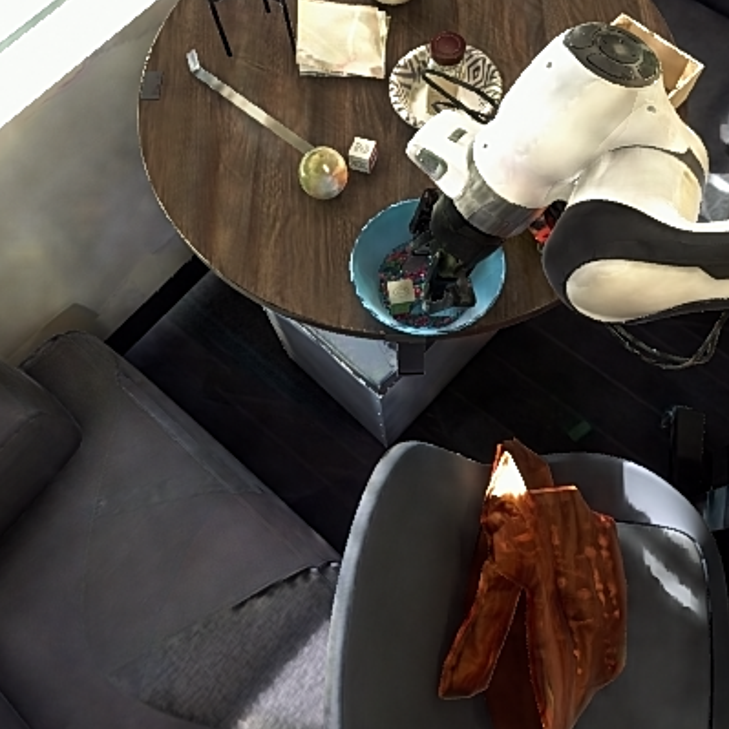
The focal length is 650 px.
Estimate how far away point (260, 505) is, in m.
1.391
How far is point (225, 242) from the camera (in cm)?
83.0
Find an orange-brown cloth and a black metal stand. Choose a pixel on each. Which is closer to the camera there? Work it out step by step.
Orange-brown cloth: at (550, 581), depth ~ 113.1 cm
Black metal stand: at (214, 11), depth ~ 86.3 cm
Comparison: 86.3 < 113.1
Closer to the camera: black metal stand
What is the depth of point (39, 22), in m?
1.236
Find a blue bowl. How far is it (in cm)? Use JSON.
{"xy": [492, 273], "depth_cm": 75.0}
